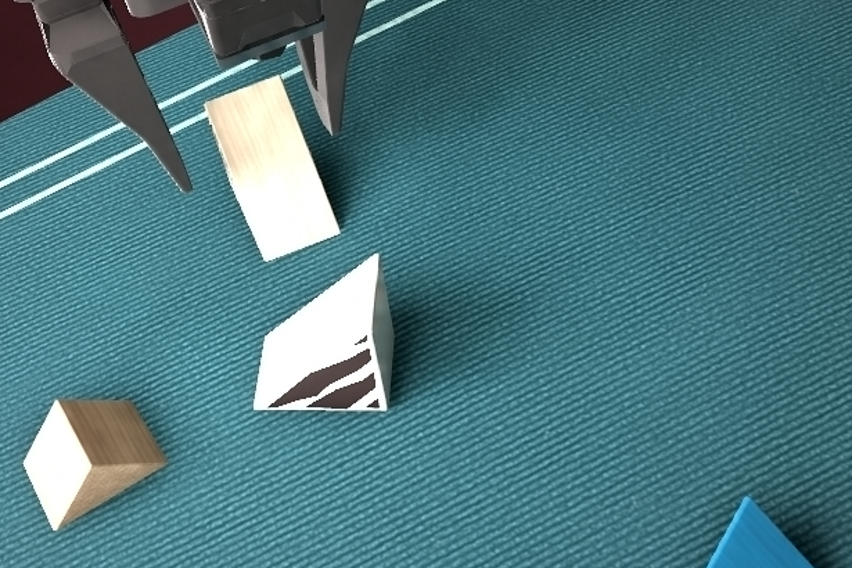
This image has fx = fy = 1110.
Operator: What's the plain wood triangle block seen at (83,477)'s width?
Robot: approx. 3.7 cm
